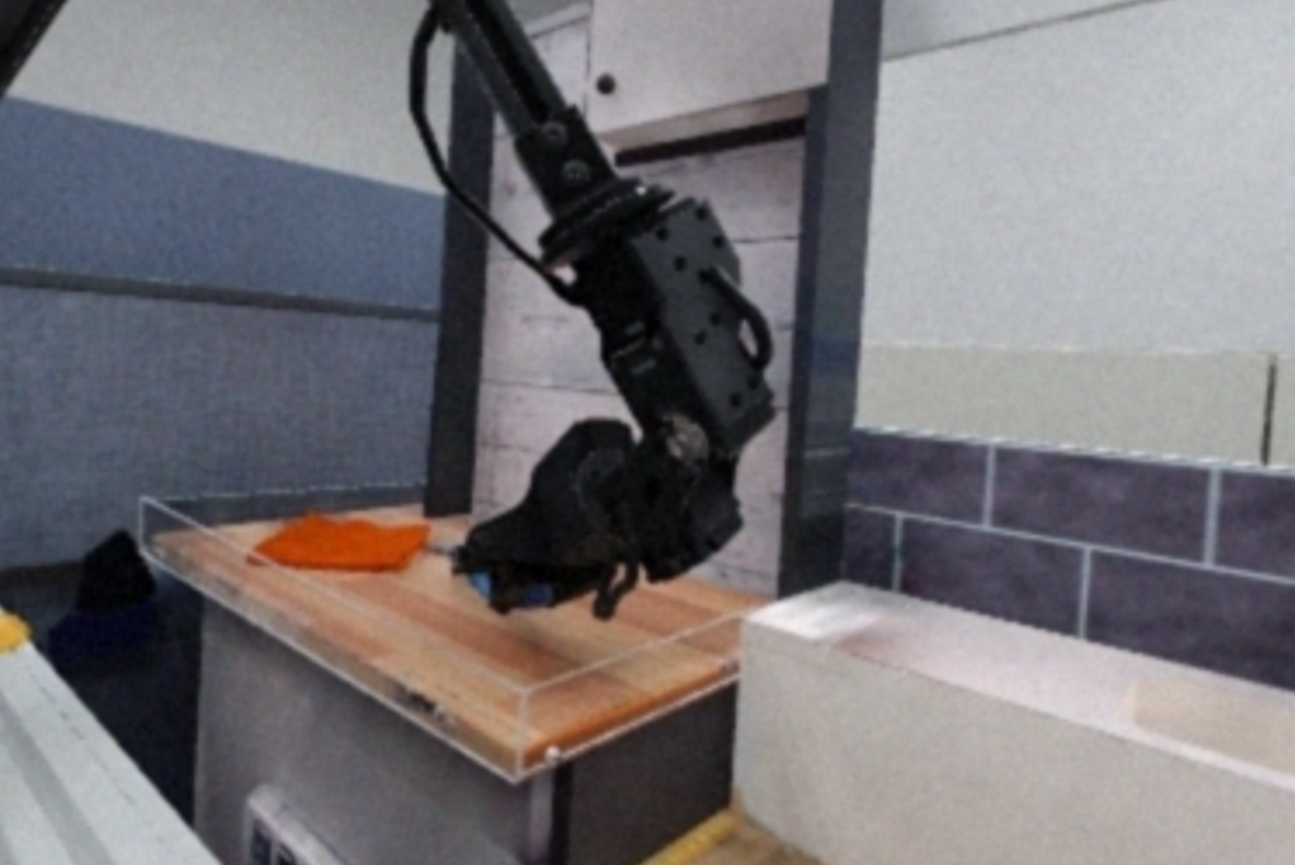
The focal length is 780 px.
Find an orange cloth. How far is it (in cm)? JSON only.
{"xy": [373, 547], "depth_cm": 53.8}
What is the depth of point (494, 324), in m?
0.687
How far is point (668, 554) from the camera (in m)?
0.280
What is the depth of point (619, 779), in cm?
33.6
